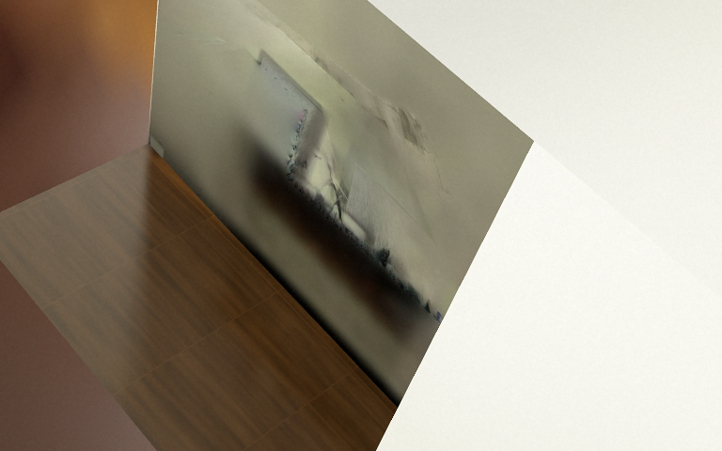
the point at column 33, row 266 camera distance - 4.30 m
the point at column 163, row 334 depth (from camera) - 4.22 m
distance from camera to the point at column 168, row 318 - 4.28 m
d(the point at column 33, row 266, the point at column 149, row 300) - 0.54 m
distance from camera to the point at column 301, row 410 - 4.14 m
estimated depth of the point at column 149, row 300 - 4.32 m
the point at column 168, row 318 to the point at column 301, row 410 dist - 0.73 m
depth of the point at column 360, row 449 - 4.08 m
